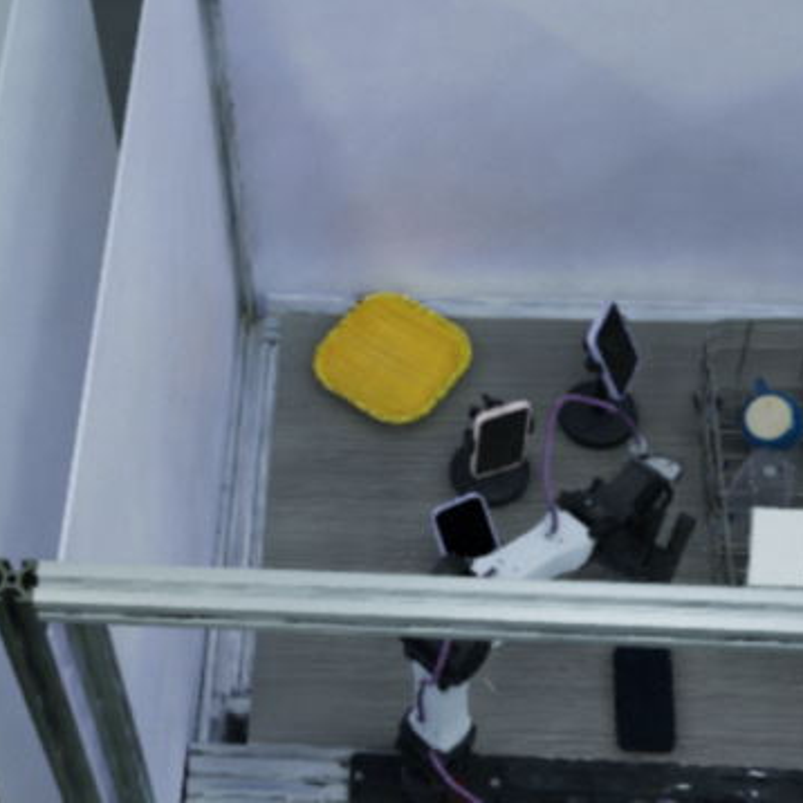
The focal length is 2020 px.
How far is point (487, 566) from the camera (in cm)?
229.4
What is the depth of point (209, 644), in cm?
280.1
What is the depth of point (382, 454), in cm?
290.5
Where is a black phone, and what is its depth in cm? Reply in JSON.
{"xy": [656, 718], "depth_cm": 263.1}
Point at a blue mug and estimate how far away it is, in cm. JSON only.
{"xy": [768, 418], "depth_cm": 274.8}
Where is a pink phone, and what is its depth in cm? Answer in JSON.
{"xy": [490, 431], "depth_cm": 267.6}
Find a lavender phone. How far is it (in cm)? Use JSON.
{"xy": [617, 377], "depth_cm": 275.8}
